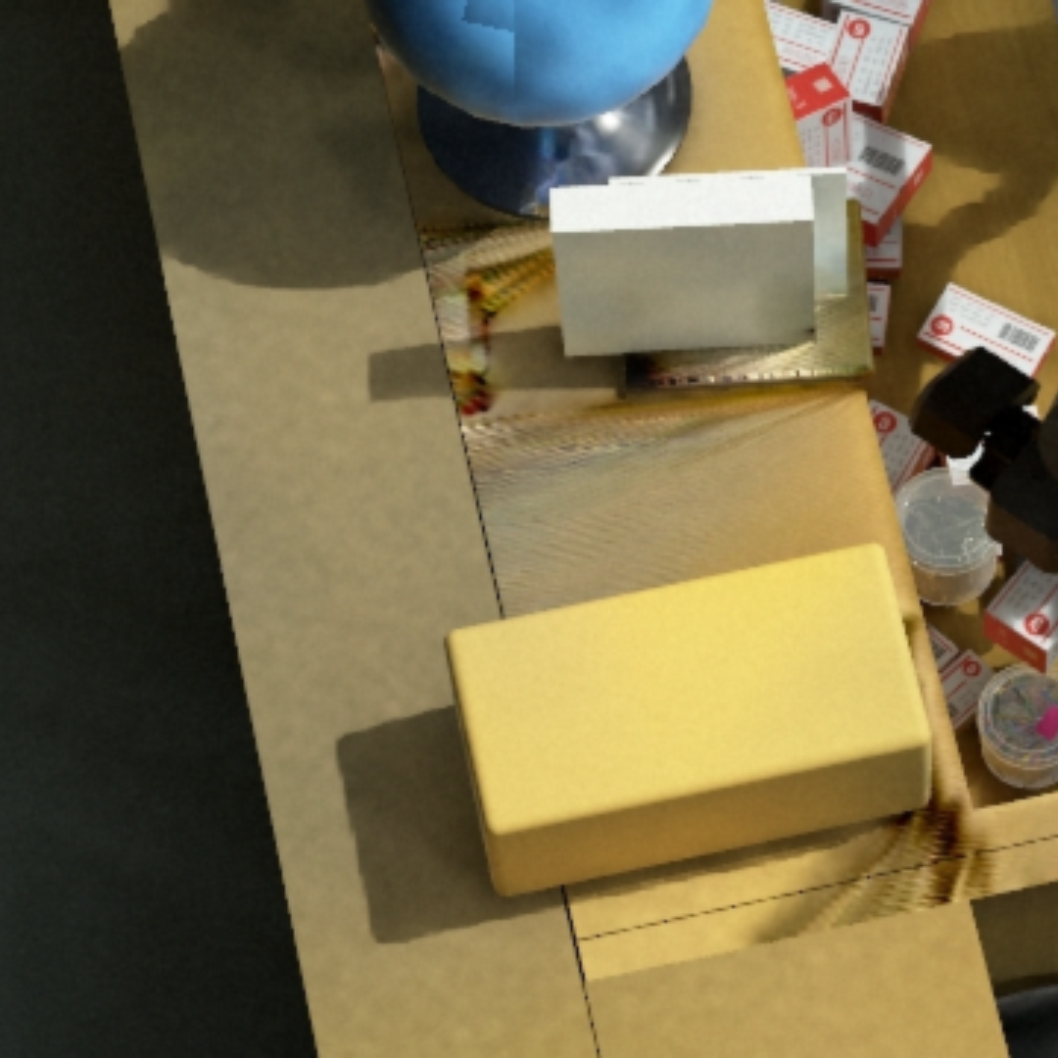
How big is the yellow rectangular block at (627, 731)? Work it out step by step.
Physical span ≈ 19.8 cm
Opposite edges: (467, 765), (913, 671)
Span in the image = √((913 − 467)² + (765 − 671)²) = 456 px
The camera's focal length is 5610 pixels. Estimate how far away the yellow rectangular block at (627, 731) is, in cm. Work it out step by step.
Depth = focal length × physical span ÷ span in the image = 5610 × 19.8 ÷ 456 = 243.6 cm
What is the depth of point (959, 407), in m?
2.73
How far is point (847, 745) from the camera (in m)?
2.43
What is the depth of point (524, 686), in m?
2.44
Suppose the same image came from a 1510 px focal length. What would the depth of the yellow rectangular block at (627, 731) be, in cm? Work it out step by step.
Depth = focal length × physical span ÷ span in the image = 1510 × 19.8 ÷ 456 = 65.6 cm
